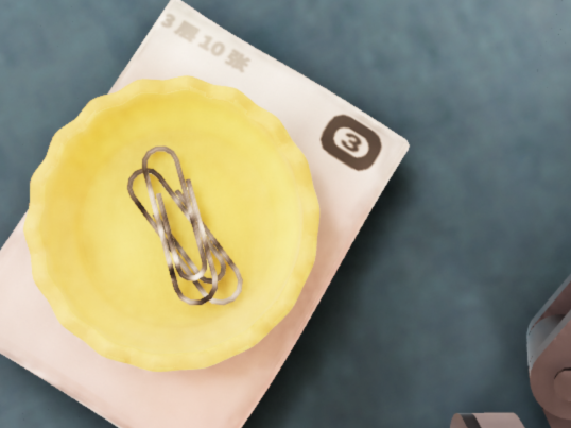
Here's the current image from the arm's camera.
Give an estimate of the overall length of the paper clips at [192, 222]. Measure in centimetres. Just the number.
2.9
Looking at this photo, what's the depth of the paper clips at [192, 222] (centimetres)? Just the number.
16.1
